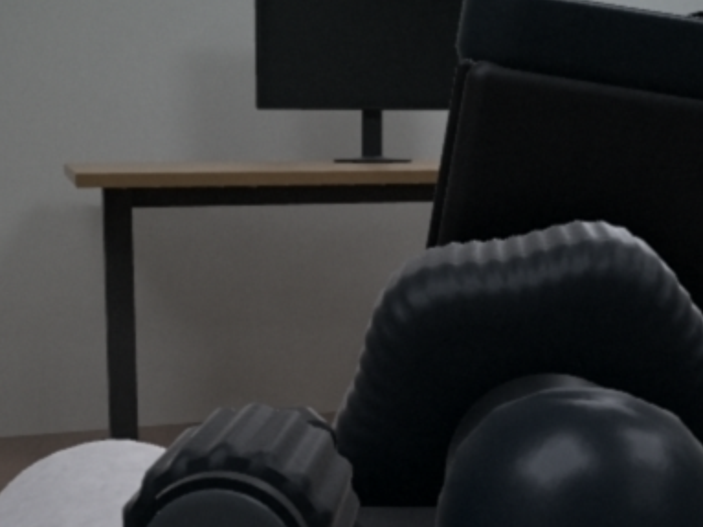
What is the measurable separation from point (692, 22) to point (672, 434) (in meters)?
0.061

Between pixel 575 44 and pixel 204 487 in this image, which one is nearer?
pixel 204 487

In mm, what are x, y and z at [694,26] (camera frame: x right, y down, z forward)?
(39, -27, 127)

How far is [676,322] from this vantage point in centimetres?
10.7

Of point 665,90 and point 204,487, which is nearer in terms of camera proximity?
point 204,487

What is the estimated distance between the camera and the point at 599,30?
0.419ft

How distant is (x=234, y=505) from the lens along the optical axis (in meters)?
0.077

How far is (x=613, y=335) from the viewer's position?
0.350 feet

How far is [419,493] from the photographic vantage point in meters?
0.111

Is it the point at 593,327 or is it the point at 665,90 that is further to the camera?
the point at 665,90

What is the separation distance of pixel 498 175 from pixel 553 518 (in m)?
0.060

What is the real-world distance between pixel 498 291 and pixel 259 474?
0.037 m

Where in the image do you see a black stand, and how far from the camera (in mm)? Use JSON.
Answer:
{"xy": [456, 459], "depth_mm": 88}

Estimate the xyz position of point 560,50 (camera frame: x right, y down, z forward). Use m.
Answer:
(0.024, -0.024, 0.128)

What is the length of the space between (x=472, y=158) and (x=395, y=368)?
0.108ft

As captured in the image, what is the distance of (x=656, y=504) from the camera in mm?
78

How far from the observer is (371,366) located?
111 millimetres

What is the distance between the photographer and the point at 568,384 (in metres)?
0.104
